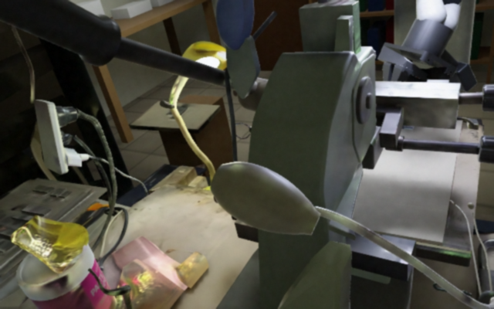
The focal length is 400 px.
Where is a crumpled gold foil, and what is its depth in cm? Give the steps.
Location: (47, 247)
Edges: (28, 221), (77, 255)
Span in the image = √((77 − 28)² + (255 − 221)²) = 60 px
True span ≈ 8.3 cm
Distance from the camera = focal length × true span ÷ span in the image = 400 × 8.3 ÷ 60 = 55.3 cm
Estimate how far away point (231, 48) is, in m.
0.362
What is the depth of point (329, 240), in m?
0.375
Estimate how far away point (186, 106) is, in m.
1.531
